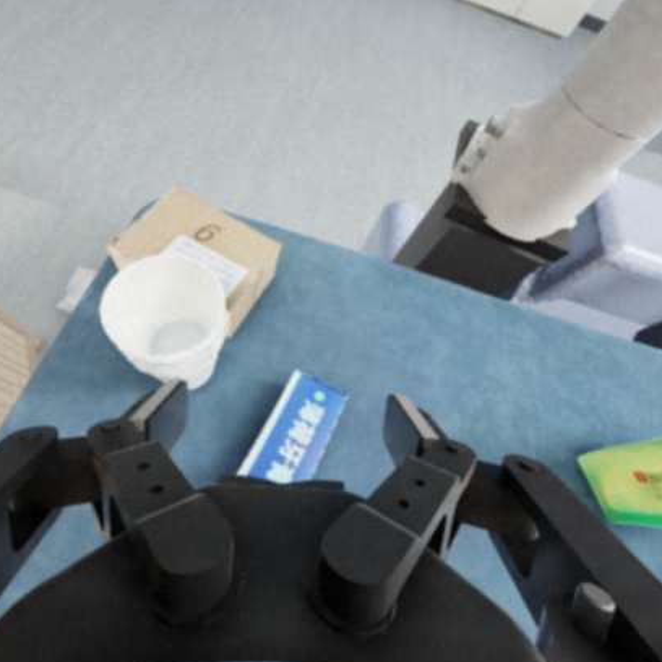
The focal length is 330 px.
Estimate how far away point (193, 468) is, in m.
0.28
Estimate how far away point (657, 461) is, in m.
0.28
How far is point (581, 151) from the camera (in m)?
0.35
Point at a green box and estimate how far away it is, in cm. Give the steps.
Position in the image: (653, 498)
Edges: (647, 439), (647, 525)
Size in pixels = 525 - 439 = 86 px
Real size ~ 7.7 cm
Distance from the camera = focal length * real size / size in pixels = 330 * 7.7 / 86 = 29.5 cm
